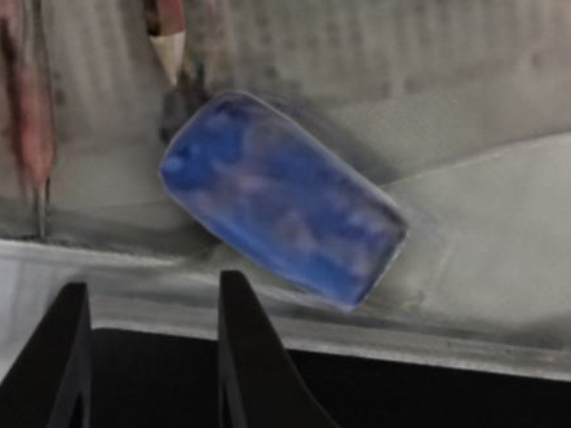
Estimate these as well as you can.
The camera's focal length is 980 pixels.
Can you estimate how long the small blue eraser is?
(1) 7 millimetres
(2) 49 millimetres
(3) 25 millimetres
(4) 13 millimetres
2
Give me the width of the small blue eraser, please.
26 millimetres.
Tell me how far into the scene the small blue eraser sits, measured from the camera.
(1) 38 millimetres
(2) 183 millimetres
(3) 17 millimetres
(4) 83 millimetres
2
